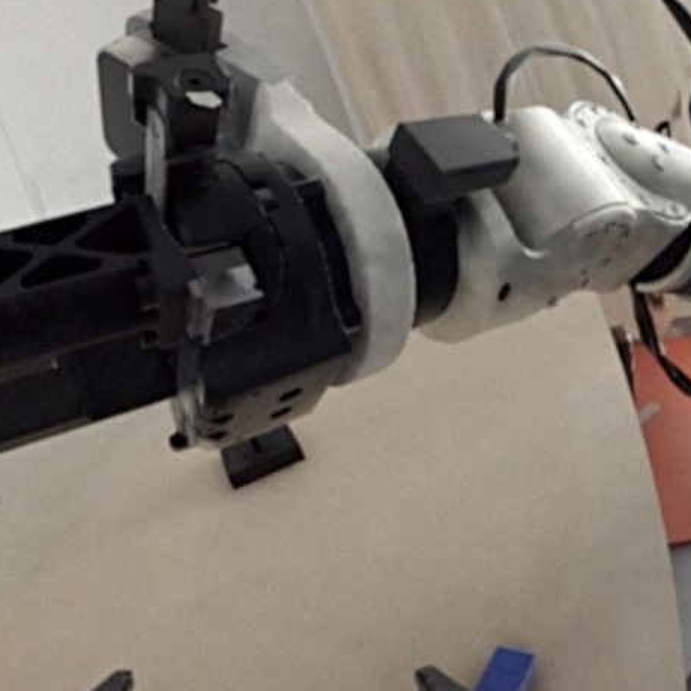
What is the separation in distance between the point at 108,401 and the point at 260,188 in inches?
2.40

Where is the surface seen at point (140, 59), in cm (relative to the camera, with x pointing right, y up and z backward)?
(-5.2, 7.4, -12.2)

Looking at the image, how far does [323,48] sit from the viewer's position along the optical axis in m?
1.520

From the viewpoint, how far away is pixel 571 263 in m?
0.137

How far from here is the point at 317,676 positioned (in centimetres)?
21.9

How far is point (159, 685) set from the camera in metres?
0.229

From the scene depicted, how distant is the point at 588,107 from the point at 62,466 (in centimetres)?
51.9

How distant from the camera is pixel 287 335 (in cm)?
9.9

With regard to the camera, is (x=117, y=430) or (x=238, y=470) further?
(x=117, y=430)

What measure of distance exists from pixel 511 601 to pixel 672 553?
105.0 cm

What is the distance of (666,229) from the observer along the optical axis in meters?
0.154

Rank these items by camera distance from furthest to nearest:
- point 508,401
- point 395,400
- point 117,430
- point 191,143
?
point 117,430, point 395,400, point 508,401, point 191,143

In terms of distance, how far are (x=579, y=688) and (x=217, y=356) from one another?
19.4 centimetres

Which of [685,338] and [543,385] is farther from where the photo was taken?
[685,338]

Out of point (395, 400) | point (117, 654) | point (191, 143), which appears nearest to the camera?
point (191, 143)

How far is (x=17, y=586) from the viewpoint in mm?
321

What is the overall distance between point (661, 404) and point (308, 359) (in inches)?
62.65

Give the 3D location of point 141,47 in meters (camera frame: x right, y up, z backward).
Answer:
(-0.053, 0.080, -0.125)

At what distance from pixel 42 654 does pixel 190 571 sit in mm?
106

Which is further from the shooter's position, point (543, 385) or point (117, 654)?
point (543, 385)

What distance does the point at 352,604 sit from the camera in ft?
0.836

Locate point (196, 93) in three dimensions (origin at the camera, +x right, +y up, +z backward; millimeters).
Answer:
(-23, 40, -78)

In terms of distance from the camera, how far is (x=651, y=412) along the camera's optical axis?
1.360m
